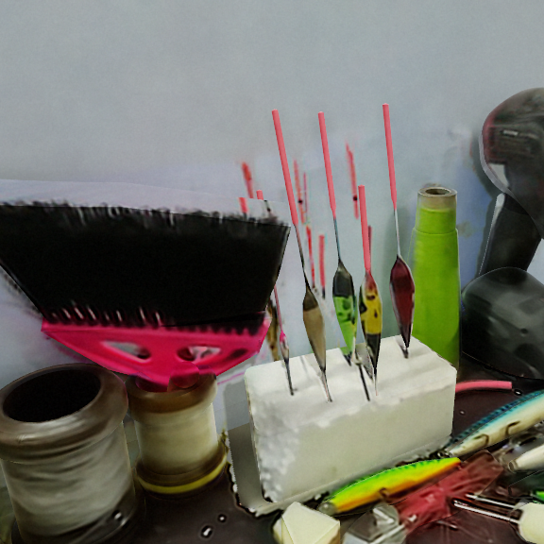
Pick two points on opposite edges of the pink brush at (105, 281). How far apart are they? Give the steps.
Actual span ≈ 14.9 cm
Opposite edges: (3, 269), (270, 302)
Span in the image = √((270 - 3)² + (302 - 269)²) = 269 px
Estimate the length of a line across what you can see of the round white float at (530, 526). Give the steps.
Actual span ≈ 2.2 cm
Opposite edges: (529, 541), (534, 503)
Span in the image = √((534 - 529)² + (541 - 503)²) = 38 px
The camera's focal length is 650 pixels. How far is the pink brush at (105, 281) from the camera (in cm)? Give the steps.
Distance from the camera = focal length · actual span / span in the image = 650 · 14.9 / 269 = 36.0 cm
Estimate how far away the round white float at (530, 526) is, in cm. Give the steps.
Distance from the camera = focal length · actual span / span in the image = 650 · 2.2 / 38 = 37.6 cm
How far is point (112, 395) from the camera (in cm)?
37.2
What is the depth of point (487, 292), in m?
0.553
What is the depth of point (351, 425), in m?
0.439
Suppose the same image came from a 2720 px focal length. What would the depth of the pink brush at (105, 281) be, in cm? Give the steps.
Distance from the camera = focal length · actual span / span in the image = 2720 · 14.9 / 269 = 150.7 cm
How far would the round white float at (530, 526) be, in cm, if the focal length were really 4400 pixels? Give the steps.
Distance from the camera = focal length · actual span / span in the image = 4400 · 2.2 / 38 = 254.7 cm
